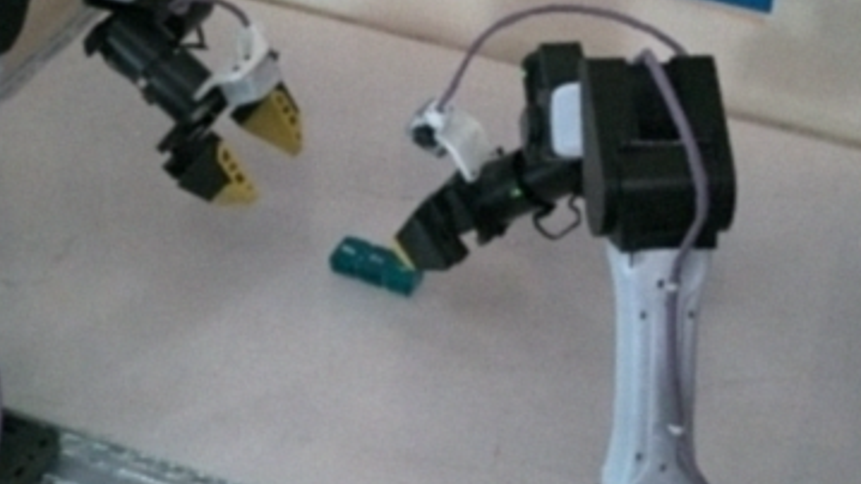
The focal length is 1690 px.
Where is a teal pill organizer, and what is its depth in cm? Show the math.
Location: (341, 262)
Opposite edges: (333, 251), (421, 280)
Size in the image = sqrt((421 - 333)^2 + (280 - 251)^2) = 93 px
Real size ≈ 8.9 cm
Depth = focal length * real size / size in the image = 1690 * 8.9 / 93 = 161.7 cm
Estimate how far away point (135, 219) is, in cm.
168.9
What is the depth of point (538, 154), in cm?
138.3
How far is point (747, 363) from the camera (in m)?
1.552
